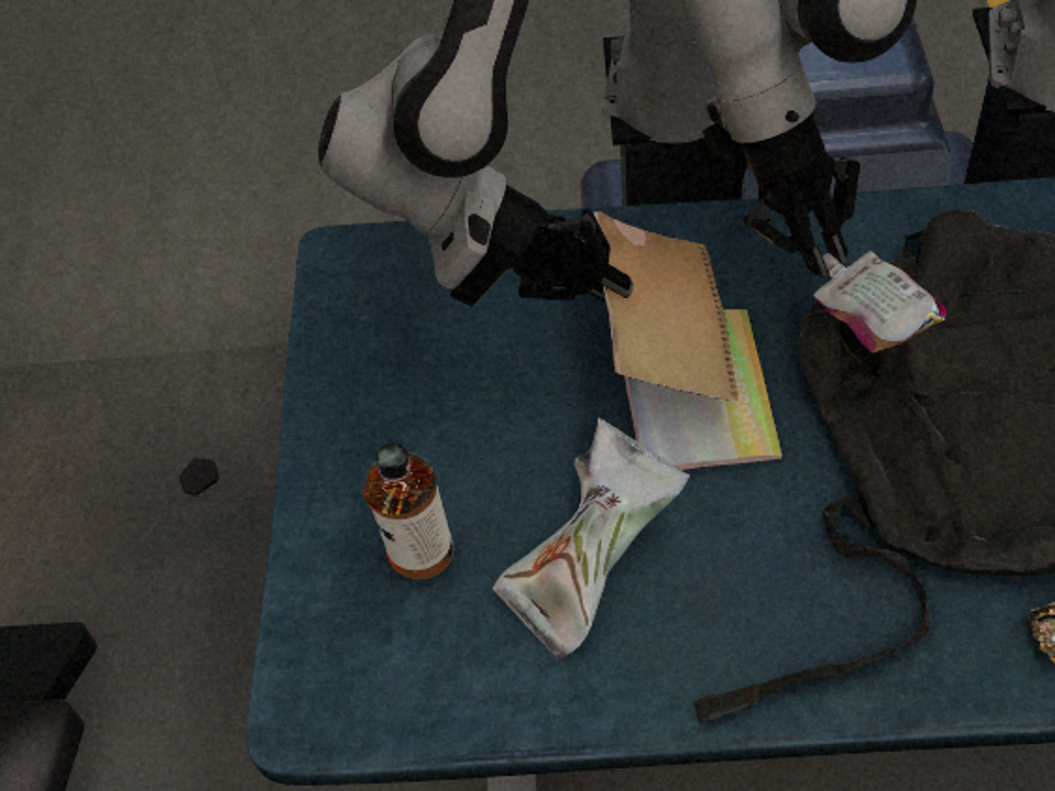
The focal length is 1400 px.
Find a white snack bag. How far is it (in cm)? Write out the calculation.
Pixel: (566, 565)
Edges: (528, 627), (644, 447)
Apparent size = √((644 - 528)² + (627 - 447)²) = 214 px
Actual size ≈ 21.4 cm
Depth = focal length · actual size / apparent size = 1400 · 21.4 / 214 = 140.0 cm
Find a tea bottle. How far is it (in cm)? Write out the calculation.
Pixel: (428, 540)
Edges: (378, 526), (442, 507)
Apparent size = √((442 - 378)² + (526 - 507)²) = 67 px
Actual size ≈ 6.3 cm
Depth = focal length · actual size / apparent size = 1400 · 6.3 / 67 = 131.6 cm
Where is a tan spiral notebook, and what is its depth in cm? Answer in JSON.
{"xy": [658, 317], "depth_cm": 145.9}
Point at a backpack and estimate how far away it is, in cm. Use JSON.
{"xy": [977, 422], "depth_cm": 145.7}
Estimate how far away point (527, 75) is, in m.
3.007
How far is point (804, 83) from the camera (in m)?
1.336
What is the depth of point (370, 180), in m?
1.311
